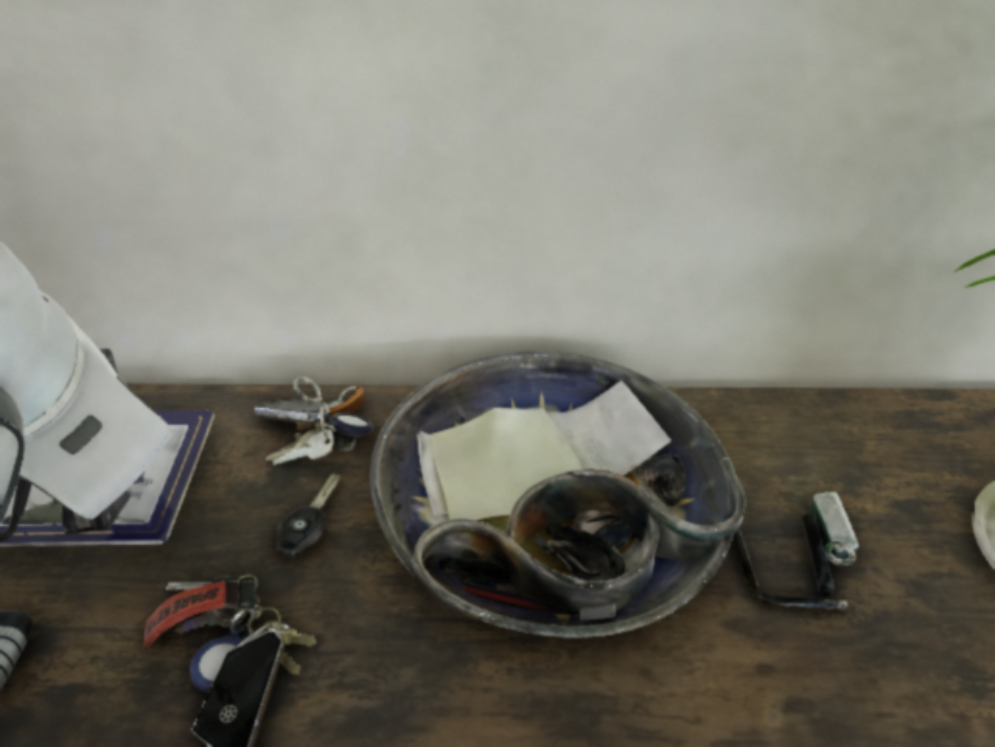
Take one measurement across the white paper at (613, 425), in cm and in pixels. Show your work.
Physical size ~ 7.0 cm
Edge pixels: (573, 451), (643, 406)
Apparent size = sqrt((643 - 573)**2 + (451 - 406)**2) = 83 px
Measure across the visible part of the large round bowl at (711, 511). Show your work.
Physical size ~ 27.3 cm
Edge pixels: (373, 452), (733, 535)
Apparent size = sqrt((733 - 373)**2 + (535 - 452)**2) = 369 px
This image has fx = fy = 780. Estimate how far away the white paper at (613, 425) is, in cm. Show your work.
Depth = focal length * physical size / apparent size = 780 * 7.0 / 83 = 65.8 cm
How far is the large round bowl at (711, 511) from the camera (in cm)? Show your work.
Depth = focal length * physical size / apparent size = 780 * 27.3 / 369 = 57.7 cm
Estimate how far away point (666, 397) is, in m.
0.67
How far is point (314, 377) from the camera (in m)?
0.75
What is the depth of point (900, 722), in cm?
48.9
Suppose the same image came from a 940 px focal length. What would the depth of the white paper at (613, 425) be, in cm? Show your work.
Depth = focal length * physical size / apparent size = 940 * 7.0 / 83 = 79.3 cm
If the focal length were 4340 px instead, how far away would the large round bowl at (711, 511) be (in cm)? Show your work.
Depth = focal length * physical size / apparent size = 4340 * 27.3 / 369 = 321.1 cm
